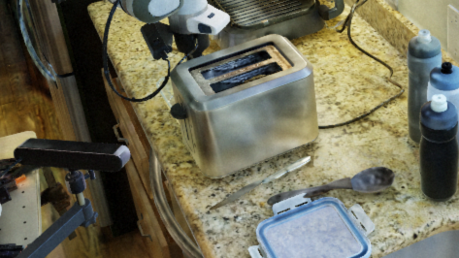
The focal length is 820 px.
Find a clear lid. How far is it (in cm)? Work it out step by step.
Pixel: (337, 246)
Opposite edges: (256, 234), (370, 251)
Span in pixels = √((370 − 256)² + (251 − 234)²) = 115 px
Physical span ≈ 21.5 cm
Distance = focal length × physical span / span in pixels = 820 × 21.5 / 115 = 153.3 cm
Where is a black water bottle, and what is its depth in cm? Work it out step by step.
Pixel: (440, 155)
Opposite edges: (419, 147), (458, 147)
Span in pixels = 458 − 419 = 39 px
Physical span ≈ 7.2 cm
Distance = focal length × physical span / span in pixels = 820 × 7.2 / 39 = 151.4 cm
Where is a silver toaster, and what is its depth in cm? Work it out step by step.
Pixel: (212, 114)
Opposite edges: (180, 127), (314, 83)
Span in pixels = √((314 − 180)² + (127 − 83)²) = 141 px
Physical span ≈ 29.1 cm
Distance = focal length × physical span / span in pixels = 820 × 29.1 / 141 = 169.2 cm
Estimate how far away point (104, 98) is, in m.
2.533
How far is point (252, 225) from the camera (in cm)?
154.1
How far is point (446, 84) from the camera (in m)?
1.536
